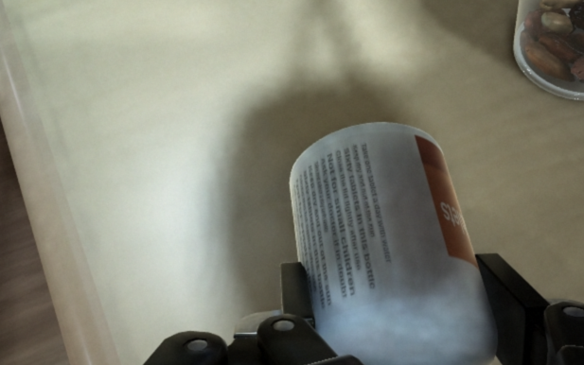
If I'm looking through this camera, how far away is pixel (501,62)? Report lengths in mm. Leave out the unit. 266
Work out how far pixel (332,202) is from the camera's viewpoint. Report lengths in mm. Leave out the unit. 156
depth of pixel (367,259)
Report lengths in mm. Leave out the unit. 142
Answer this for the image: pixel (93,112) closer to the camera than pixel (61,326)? Nope.
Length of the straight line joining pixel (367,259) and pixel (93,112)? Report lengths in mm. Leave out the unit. 162
